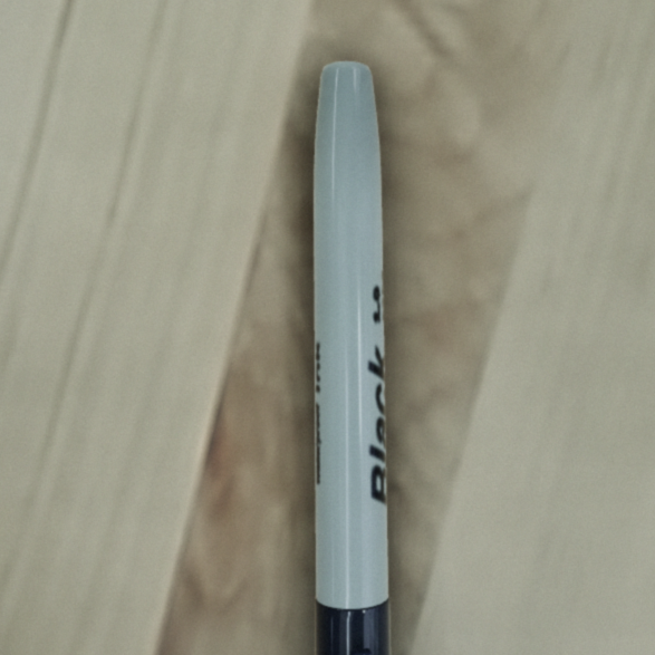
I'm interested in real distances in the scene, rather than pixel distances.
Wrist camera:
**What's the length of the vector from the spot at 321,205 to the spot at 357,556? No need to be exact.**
6 cm

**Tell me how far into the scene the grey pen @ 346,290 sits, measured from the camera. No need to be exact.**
14 cm

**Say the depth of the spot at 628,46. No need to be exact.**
15 cm

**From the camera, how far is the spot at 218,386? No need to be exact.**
16 cm

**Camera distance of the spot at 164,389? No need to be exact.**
16 cm

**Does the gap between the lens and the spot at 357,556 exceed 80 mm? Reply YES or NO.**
YES

